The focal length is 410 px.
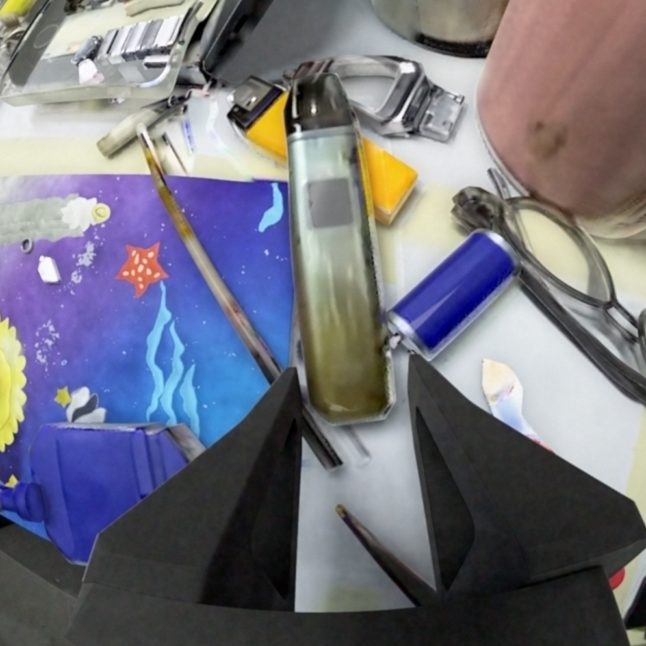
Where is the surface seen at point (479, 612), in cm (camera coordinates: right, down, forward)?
(1.7, 3.4, 3.6)

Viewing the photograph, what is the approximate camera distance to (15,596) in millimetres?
352

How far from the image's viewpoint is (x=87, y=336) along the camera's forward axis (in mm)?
135

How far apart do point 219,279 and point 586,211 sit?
0.128 metres

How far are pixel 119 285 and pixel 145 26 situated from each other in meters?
0.118

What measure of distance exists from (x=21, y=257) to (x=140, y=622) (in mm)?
161

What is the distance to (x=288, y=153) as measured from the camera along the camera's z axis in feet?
0.399

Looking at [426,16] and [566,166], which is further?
[426,16]

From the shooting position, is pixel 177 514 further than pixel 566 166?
No

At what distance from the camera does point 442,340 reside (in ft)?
0.388

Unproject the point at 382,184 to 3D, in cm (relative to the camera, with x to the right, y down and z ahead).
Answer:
(2.0, -4.6, 12.9)

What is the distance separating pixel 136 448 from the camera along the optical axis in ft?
0.374

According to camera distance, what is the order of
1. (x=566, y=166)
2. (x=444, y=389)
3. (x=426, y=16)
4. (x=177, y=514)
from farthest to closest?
(x=426, y=16) > (x=566, y=166) > (x=444, y=389) > (x=177, y=514)

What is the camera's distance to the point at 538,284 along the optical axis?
0.126 metres

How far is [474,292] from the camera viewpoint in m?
0.116

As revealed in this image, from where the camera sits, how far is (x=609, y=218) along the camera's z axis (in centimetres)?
11.4

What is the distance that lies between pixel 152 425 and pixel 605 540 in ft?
0.403
